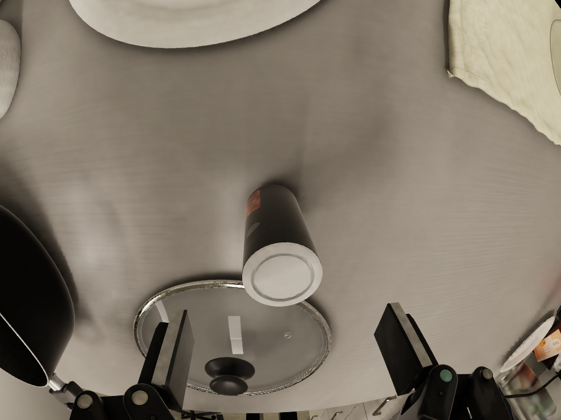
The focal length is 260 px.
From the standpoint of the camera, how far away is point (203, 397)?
34.1 centimetres

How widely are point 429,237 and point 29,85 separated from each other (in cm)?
41.2

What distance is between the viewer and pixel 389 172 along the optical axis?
0.204m

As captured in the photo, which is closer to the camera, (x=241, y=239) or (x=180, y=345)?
(x=180, y=345)

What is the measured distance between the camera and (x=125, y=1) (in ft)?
0.394

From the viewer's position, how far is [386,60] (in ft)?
0.542

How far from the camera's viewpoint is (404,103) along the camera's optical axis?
0.592 ft

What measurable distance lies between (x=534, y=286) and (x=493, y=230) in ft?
0.954

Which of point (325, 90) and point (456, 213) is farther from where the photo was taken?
point (456, 213)

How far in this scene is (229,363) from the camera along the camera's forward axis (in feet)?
0.789

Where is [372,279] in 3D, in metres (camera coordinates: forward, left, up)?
(0.252, -0.097, -0.071)

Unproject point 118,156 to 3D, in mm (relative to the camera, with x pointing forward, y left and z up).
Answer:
(175, 127, 45)

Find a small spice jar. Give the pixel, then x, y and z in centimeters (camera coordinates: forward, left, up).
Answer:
(281,208), at (15.6, 0.0, 0.1)

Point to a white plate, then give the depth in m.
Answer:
[510, 359], 0.494 m

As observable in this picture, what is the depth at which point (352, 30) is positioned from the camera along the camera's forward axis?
0.507 ft

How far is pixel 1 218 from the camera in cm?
14.5

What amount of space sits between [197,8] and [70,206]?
20.2 cm

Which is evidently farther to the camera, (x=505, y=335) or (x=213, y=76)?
(x=505, y=335)

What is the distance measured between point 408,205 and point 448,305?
0.639 feet
